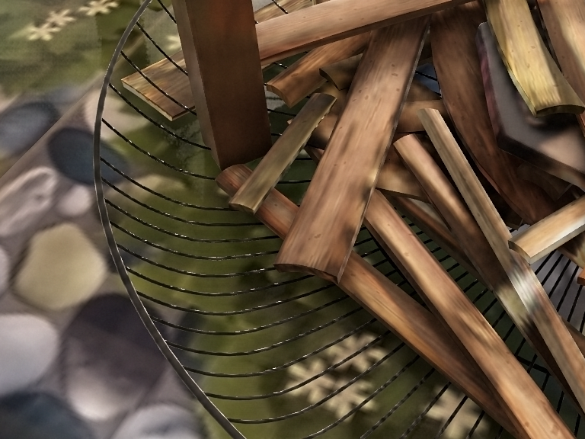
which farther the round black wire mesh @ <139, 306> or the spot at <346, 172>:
spot at <346, 172>
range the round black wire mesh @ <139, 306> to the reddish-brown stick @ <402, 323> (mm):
108
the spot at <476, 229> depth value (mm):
348
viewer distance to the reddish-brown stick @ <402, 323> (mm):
328
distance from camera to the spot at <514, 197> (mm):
355
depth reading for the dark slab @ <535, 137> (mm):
354
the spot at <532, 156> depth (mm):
350
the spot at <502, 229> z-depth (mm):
344
